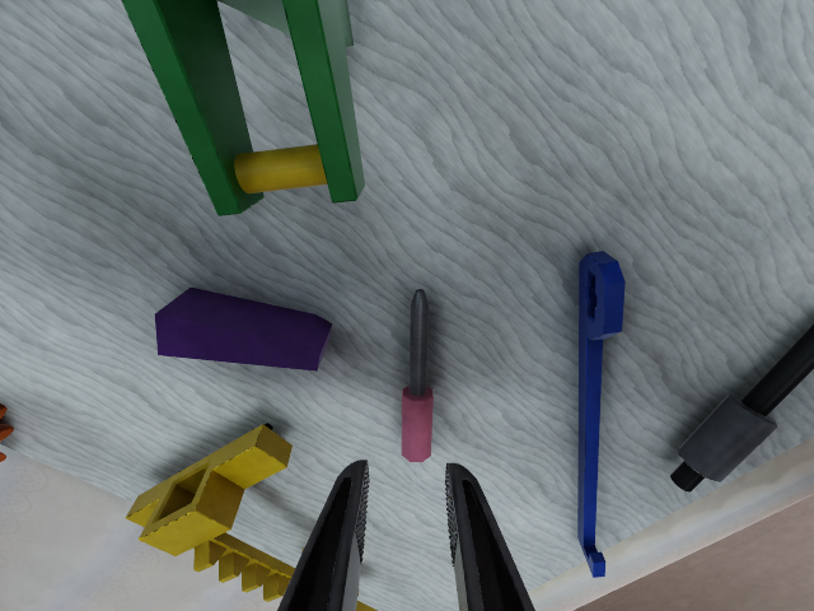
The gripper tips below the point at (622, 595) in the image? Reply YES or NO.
NO
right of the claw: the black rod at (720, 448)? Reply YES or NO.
YES
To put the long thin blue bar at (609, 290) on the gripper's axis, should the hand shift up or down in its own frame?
up
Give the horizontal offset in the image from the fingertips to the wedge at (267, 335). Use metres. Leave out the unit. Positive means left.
0.047
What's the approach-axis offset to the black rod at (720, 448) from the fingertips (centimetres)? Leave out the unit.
2.5
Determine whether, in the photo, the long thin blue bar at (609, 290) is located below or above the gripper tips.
above
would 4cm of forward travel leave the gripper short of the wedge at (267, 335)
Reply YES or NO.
NO
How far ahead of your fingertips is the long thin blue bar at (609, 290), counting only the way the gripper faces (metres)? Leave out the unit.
0.017
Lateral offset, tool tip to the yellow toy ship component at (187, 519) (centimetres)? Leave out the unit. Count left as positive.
8.4
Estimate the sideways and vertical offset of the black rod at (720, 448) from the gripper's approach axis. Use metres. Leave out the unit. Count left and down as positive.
(-0.128, 0.012)
